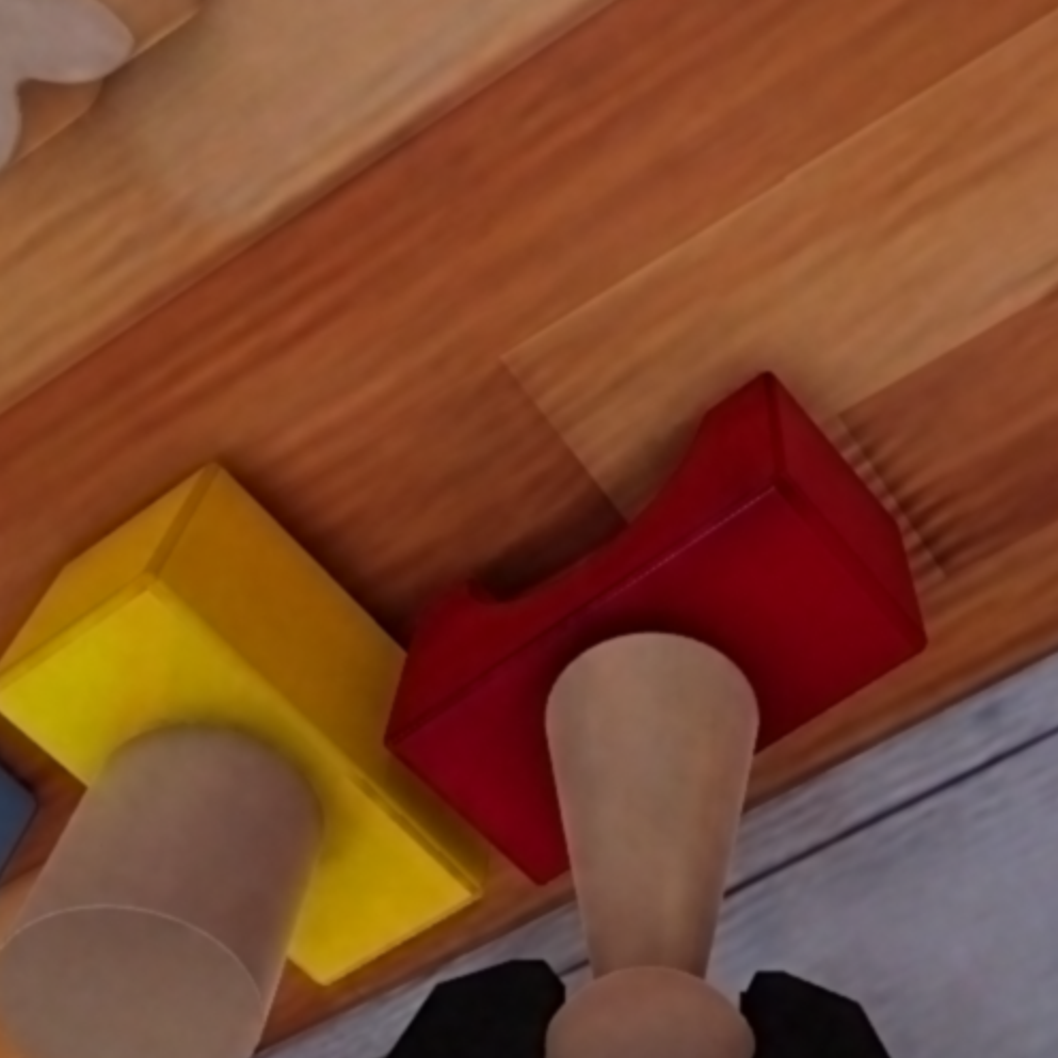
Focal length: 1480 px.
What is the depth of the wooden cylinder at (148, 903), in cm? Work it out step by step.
Actual size ≈ 2.8 cm
Endpoints: (51, 855), (281, 970)
Size in pixels = √((281 - 51)² + (970 - 855)²) = 257 px
Distance = focal length × actual size / size in pixels = 1480 × 2.8 / 257 = 16.1 cm
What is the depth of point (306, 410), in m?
0.190
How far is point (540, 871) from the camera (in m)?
0.187
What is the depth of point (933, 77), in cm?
17.1
